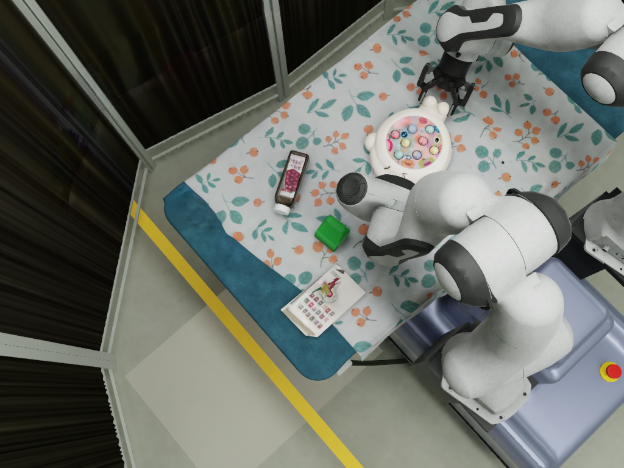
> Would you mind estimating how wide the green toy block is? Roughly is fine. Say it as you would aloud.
Seven centimetres.
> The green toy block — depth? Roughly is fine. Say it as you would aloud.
One hundred sixty-one centimetres.
